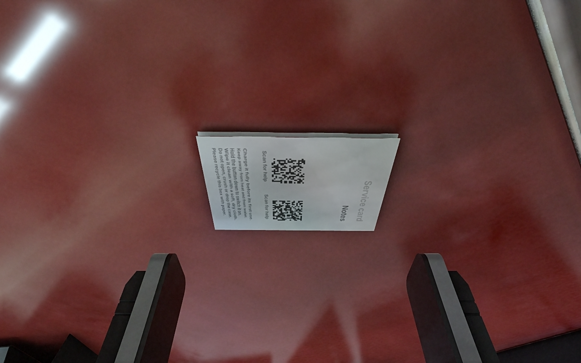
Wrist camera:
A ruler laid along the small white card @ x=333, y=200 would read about 2.8 in.
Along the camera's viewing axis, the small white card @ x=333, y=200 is 5.6 in out.
